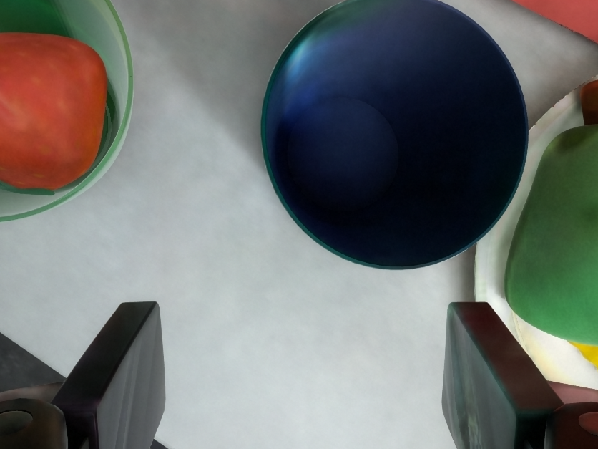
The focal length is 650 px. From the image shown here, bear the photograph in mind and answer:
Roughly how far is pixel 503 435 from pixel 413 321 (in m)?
0.187

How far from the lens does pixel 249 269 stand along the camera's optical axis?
25.8 centimetres

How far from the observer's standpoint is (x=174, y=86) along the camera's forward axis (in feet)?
0.829

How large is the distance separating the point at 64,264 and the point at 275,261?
0.266ft

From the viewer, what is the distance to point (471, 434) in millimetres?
98

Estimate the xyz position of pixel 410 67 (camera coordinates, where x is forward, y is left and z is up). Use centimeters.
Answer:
(22.3, -3.8, 5.4)

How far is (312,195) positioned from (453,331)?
5.84 inches

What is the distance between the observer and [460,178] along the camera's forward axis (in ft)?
0.720

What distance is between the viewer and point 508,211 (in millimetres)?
251

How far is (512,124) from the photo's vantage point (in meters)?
0.192

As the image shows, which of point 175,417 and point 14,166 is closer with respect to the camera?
point 14,166

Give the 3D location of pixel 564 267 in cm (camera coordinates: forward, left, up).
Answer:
(20.9, -8.6, -1.4)

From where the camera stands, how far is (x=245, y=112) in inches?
10.10

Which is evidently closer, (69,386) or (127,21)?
(69,386)

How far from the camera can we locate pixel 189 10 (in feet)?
0.830

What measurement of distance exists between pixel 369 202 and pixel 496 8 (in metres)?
0.098

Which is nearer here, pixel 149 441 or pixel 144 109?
pixel 149 441
